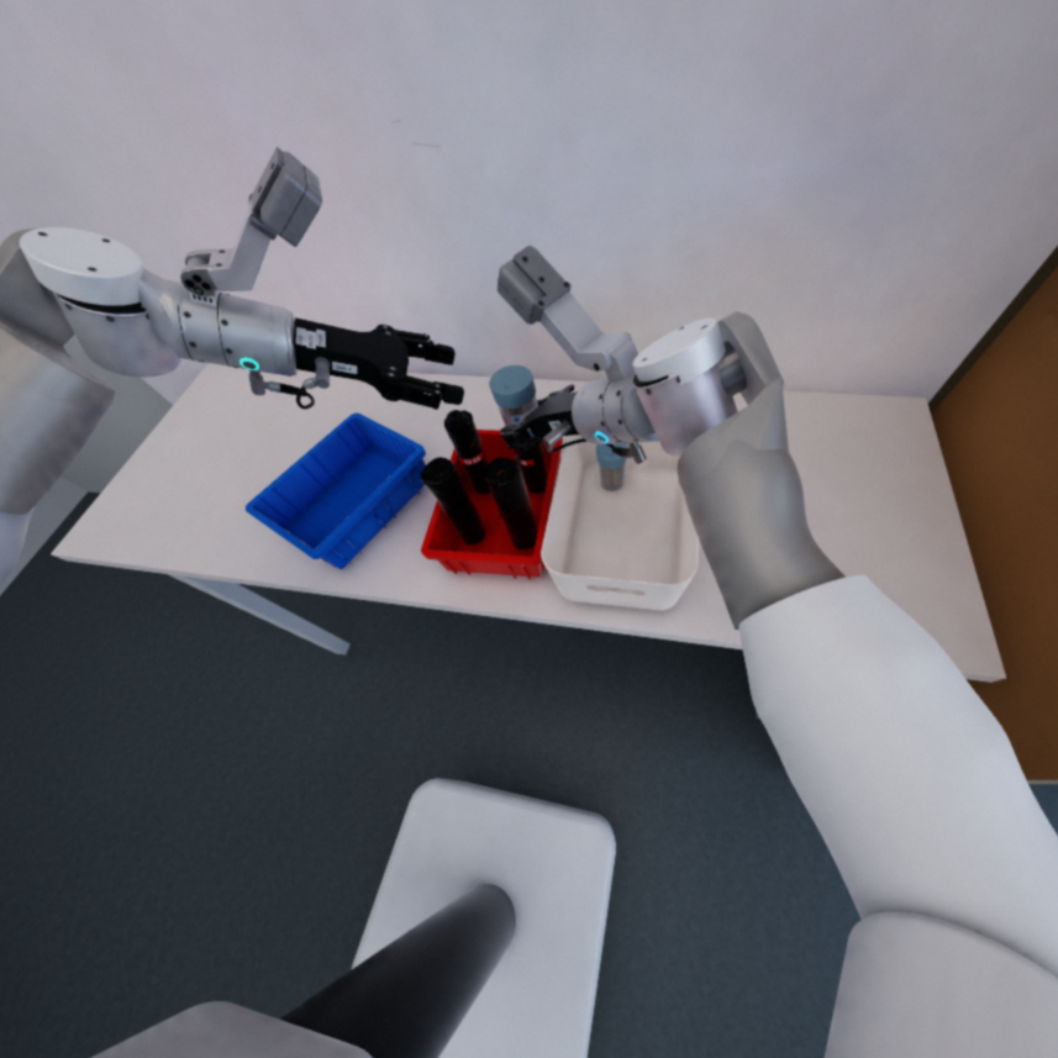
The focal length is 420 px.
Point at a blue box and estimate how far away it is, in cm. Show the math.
Position in the image: (346, 515)
Opposite edges: (290, 543), (397, 433)
Apparent size = √((397 − 290)² + (543 − 433)²) = 153 px
Actual size ≈ 24.2 cm
Depth = focal length × actual size ÷ apparent size = 420 × 24.2 ÷ 153 = 66.4 cm
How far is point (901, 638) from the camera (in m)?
0.186
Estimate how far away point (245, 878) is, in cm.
112.8
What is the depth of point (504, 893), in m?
0.848
